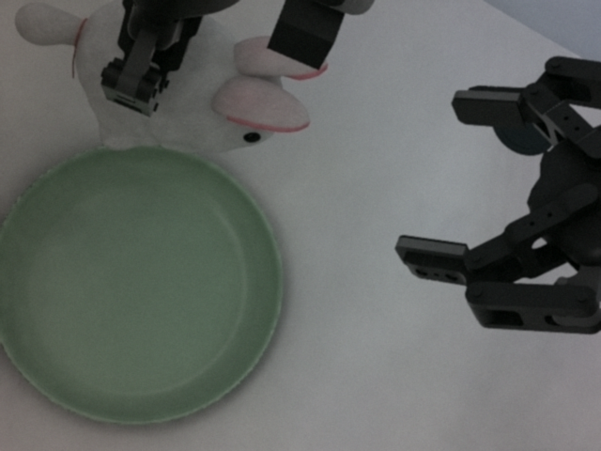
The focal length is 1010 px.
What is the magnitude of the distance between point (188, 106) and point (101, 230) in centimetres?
19.5

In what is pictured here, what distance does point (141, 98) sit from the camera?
1.557 ft

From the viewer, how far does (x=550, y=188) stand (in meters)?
0.483

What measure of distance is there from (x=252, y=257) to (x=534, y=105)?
0.937 feet

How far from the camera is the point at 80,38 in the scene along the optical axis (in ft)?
1.864

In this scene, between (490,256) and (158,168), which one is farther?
(158,168)

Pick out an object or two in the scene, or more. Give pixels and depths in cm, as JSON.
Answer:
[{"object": "green plate", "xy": [132, 316], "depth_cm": 70.6}]

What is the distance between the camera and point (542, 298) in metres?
0.452

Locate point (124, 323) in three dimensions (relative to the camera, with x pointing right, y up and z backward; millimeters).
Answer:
(-122, -68, -703)

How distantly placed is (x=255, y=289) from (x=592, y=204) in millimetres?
321

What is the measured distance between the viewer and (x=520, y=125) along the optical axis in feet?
1.755

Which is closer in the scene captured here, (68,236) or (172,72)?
(172,72)

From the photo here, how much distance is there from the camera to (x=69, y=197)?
72.1cm

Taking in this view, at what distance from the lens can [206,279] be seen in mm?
728

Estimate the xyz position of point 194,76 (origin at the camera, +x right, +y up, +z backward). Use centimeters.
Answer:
(-5.8, 8.1, -55.2)

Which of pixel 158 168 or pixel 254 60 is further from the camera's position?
pixel 158 168

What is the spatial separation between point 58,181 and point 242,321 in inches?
6.43

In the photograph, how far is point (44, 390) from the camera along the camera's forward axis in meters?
0.654
